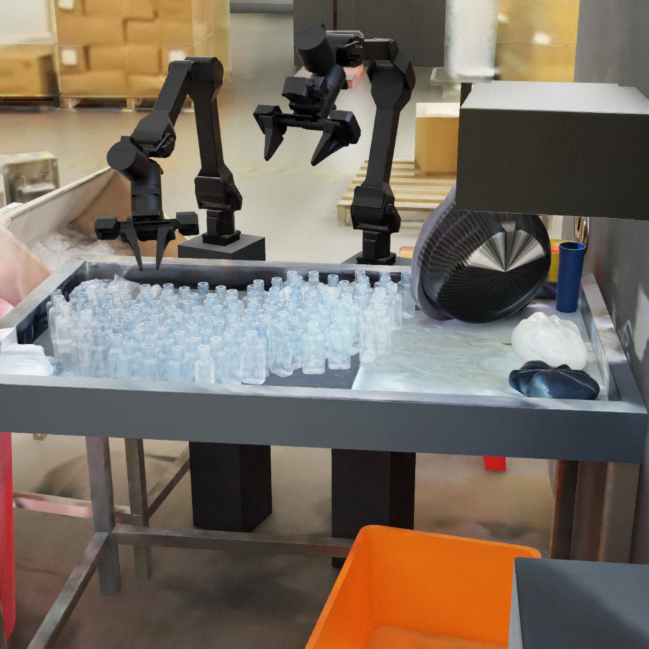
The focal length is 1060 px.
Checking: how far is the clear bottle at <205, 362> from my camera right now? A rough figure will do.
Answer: 5 feet
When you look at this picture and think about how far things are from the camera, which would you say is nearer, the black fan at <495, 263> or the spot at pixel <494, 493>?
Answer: The black fan at <495, 263>
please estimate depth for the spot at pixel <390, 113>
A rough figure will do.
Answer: 7 feet
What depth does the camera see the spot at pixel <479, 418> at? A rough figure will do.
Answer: 5 feet
